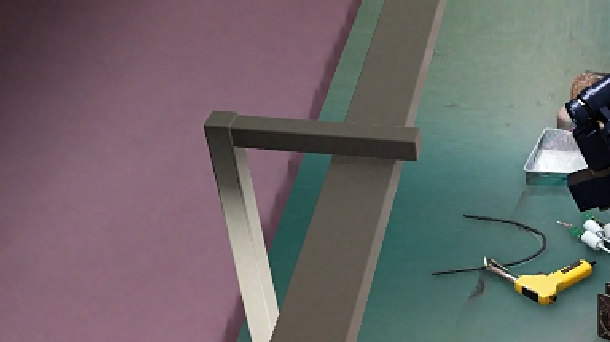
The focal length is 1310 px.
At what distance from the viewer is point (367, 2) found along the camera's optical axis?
3815mm

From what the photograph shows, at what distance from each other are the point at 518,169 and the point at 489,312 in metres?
0.495

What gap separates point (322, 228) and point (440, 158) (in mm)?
1891

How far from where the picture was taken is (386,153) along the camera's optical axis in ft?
4.455

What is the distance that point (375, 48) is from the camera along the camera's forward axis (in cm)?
154.7

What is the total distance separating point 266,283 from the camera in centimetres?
155.0

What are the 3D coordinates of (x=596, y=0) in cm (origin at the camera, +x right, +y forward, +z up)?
(81.9, 365.0, 47.9)

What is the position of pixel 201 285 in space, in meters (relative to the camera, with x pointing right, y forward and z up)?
(-0.322, 4.083, -0.357)

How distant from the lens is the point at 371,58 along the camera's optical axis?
153.1cm

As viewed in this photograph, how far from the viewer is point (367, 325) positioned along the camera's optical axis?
2.720 m

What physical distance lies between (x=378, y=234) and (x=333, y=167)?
115 millimetres

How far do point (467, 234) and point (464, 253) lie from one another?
0.214ft

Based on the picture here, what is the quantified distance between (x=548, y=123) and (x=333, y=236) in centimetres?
202.7

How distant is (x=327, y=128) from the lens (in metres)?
1.378

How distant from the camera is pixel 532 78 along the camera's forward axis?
11.089 ft

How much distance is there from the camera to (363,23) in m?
3.723

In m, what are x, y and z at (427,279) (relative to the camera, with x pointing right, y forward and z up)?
(0.264, 2.808, -0.233)
